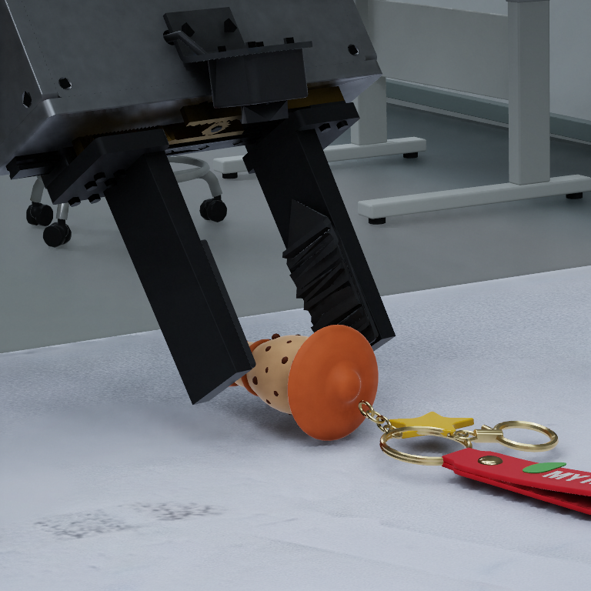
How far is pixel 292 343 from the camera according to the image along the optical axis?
0.712 meters

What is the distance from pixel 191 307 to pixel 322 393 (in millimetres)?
50

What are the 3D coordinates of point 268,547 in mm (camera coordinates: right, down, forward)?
(-8, 71, 609)

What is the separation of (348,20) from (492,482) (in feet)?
0.650

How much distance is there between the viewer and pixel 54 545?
61.7 cm

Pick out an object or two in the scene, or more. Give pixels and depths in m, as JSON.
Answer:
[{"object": "cowboy keychain", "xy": [338, 374], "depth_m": 0.698}]

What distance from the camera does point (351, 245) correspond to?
28.80 inches

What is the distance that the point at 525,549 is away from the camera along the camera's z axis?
60.1 cm

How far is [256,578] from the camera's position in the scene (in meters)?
0.585

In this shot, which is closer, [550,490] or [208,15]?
[550,490]

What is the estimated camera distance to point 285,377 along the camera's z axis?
27.80 inches

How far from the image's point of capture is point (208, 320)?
27.14 inches

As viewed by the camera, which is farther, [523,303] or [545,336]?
[523,303]

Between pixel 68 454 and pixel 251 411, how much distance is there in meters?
0.074

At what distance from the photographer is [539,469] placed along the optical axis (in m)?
0.646

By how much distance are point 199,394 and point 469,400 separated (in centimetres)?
10.6

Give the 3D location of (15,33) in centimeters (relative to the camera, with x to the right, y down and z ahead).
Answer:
(-8.9, -8.3, 68.3)

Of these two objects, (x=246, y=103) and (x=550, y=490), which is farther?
(x=246, y=103)
